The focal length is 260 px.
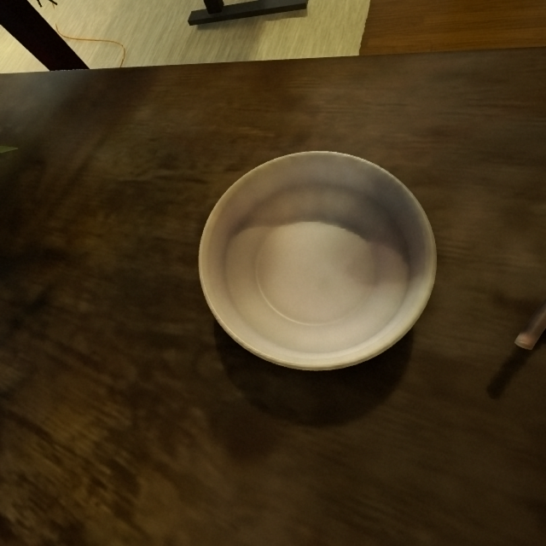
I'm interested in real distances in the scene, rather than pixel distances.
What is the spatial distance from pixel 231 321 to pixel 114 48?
2.298 m

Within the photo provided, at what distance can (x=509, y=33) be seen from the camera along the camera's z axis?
39.78 inches

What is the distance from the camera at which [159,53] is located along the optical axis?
4.877ft

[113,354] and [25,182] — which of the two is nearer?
[113,354]

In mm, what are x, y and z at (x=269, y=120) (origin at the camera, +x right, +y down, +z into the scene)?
(-2, -96, 162)

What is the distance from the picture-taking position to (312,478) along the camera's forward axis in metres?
0.102

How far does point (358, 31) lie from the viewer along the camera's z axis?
1.179 meters

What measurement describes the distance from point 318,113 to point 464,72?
7.9 centimetres

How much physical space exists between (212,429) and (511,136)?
19.7 centimetres

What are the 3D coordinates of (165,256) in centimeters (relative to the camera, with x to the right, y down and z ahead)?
(-6.3, -1.0, 15.0)

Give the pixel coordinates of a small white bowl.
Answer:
[358,232]

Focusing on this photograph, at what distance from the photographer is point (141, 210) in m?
0.165

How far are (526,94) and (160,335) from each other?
0.223 m

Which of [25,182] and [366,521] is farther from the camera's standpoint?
[25,182]

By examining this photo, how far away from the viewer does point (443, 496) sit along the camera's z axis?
0.301 feet

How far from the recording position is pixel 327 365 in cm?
8.5

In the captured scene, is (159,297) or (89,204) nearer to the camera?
(159,297)

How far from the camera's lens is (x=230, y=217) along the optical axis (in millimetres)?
122
